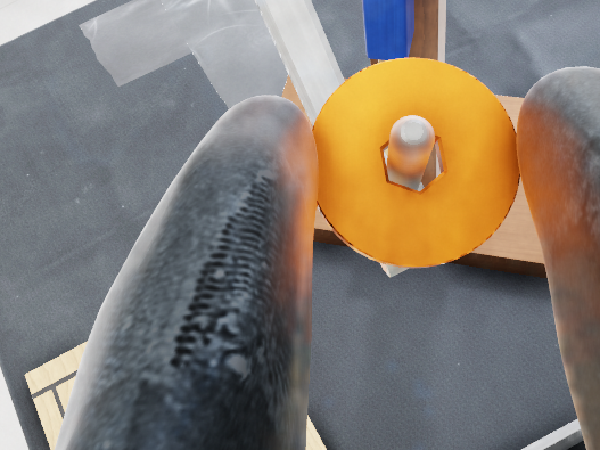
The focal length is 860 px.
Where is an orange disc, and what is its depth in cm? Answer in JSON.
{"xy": [395, 84], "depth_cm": 10.6}
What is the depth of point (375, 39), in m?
0.276
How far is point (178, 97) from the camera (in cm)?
47.8
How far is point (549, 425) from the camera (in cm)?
35.4
